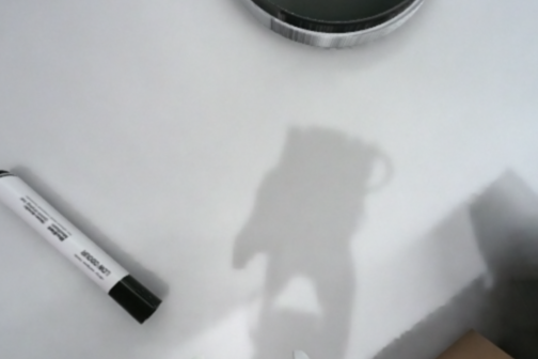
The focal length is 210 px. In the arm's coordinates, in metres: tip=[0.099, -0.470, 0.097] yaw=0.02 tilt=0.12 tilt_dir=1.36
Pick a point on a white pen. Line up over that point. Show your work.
White pen: pixel (94, 255)
Spot straight below the gripper: (268, 303)
Offset right in the image ≈ -0.115 m
Offset up in the image ≈ 0.039 m
Image right, in the arm's axes = (cos(yaw), sin(yaw)) = (cos(0.02), sin(0.02)) = (1.000, 0.020)
Image up, in the arm's axes = (-sin(yaw), cos(yaw)) = (-0.020, 1.000)
Move = offset right * image right + offset up * image up = -0.115 * (1.000, 0.020) + 0.039 * (-0.020, 1.000) = (-0.116, 0.037) m
Target = tip + move = (0.099, -0.470) + (-0.116, 0.037) = (-0.017, -0.433) m
Distance to move = sqrt((-0.116)^2 + 0.037^2) = 0.122 m
Lined up before moving (within 0.02 m)? 0.122 >= 0.02, so no
